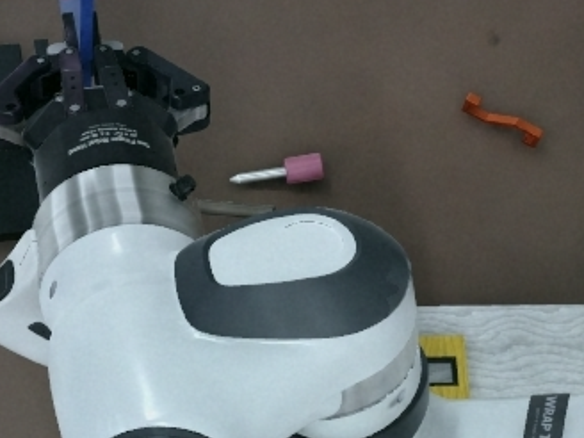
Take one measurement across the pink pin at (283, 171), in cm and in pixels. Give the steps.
Real size ≈ 7.0 cm
Edge pixels: (229, 180), (321, 165)
Size in pixels = √((321 - 229)² + (180 - 165)²) = 93 px
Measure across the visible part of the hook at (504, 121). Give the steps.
Real size ≈ 6.5 cm
Edge pixels: (465, 101), (539, 139)
Size in pixels = √((539 - 465)² + (139 - 101)²) = 83 px
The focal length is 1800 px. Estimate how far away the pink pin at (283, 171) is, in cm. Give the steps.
Distance from the camera = focal length · real size / size in pixels = 1800 · 7.0 / 93 = 135.5 cm
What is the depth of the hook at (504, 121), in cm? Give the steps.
Distance from the camera = focal length · real size / size in pixels = 1800 · 6.5 / 83 = 141.0 cm
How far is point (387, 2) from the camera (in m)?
1.428
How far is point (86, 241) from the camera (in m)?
0.871
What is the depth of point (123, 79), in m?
1.002
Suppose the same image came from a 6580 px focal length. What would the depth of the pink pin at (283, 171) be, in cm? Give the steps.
Distance from the camera = focal length · real size / size in pixels = 6580 · 7.0 / 93 = 495.3 cm
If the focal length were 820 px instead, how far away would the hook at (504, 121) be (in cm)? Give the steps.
Distance from the camera = focal length · real size / size in pixels = 820 · 6.5 / 83 = 64.2 cm
